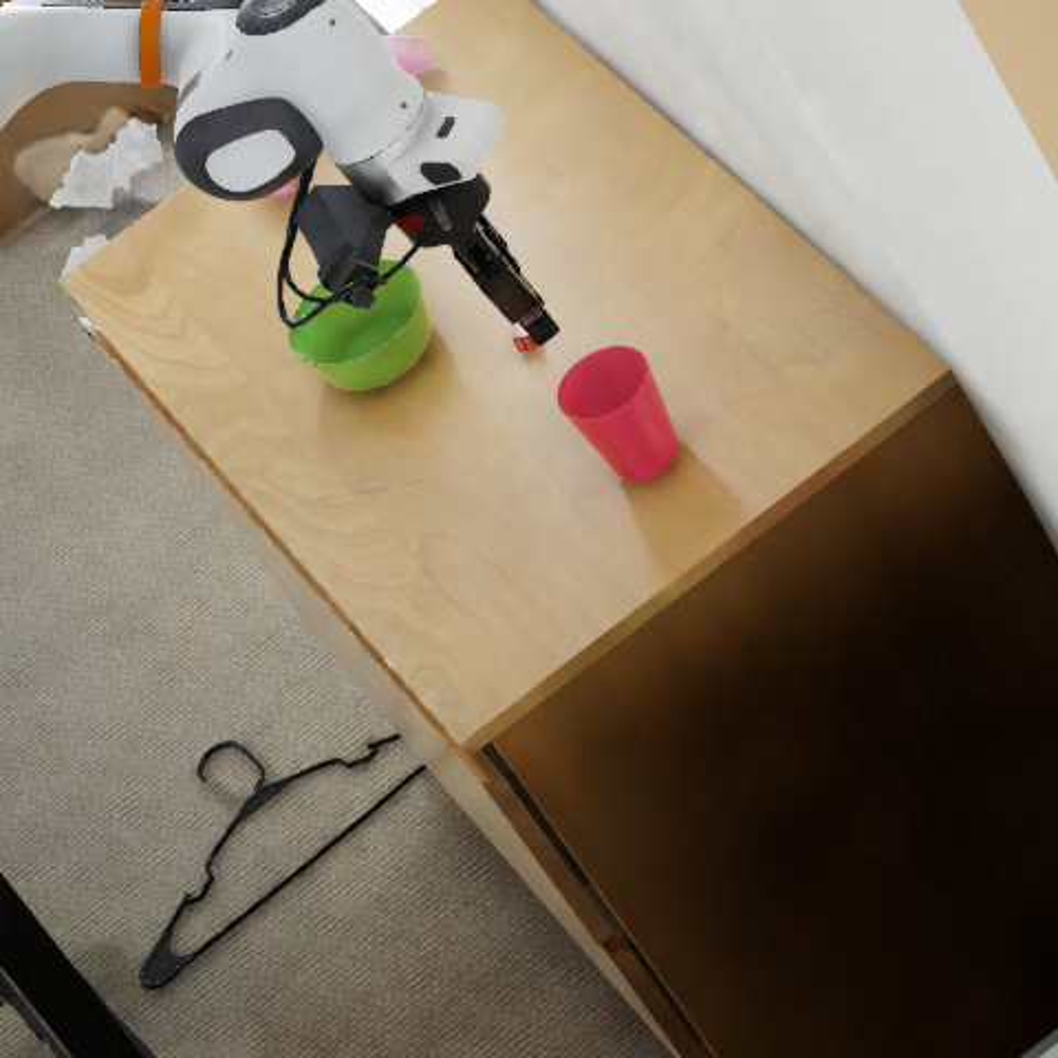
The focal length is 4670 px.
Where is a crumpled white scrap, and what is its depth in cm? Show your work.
Pixel: (87, 173)
Opposite edges: (65, 204), (156, 125)
Span in the image = √((156 − 65)² + (204 − 125)²) = 121 px
Physical span ≈ 14.2 cm
Distance = focal length × physical span / span in the image = 4670 × 14.2 / 121 = 548.0 cm
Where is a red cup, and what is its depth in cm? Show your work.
Pixel: (605, 404)
Opposite edges: (588, 354), (650, 477)
Span in the image = √((650 − 588)² + (477 − 354)²) = 138 px
Physical span ≈ 10.7 cm
Distance = focal length × physical span / span in the image = 4670 × 10.7 / 138 = 362.1 cm
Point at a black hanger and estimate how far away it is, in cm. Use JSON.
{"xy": [153, 970], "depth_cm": 461.5}
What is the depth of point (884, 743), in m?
3.743
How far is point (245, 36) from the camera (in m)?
3.404
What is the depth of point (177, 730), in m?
4.845
